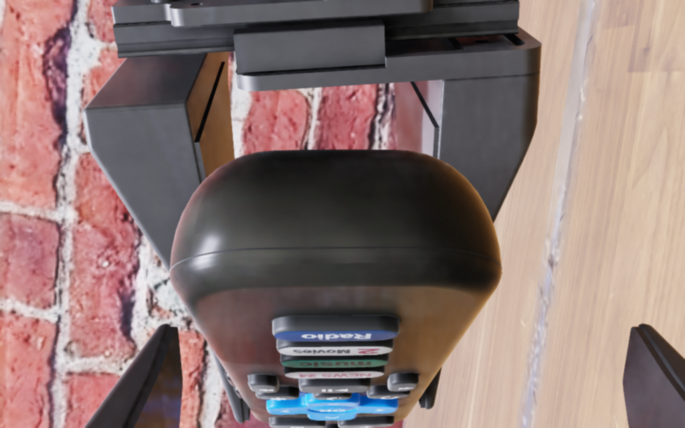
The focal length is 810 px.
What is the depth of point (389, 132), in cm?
76.6
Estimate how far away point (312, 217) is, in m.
0.091
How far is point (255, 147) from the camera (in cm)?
74.8
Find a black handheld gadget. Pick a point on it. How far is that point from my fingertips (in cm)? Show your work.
Where the fingertips would meet: pixel (402, 355), depth ≈ 13.2 cm
Black handheld gadget: pixel (356, 343), depth ≈ 11.4 cm
Forward = object depth - fingertip depth = 11.4 - 13.2 = -1.8 cm
Right of the fingertips ≈ -0.8 cm
Down from the fingertips ≈ -0.5 cm
Total distance = √(forward² + right² + down²) = √((-1.8)² + (-0.8)² + (-0.5)²) = 2.0 cm
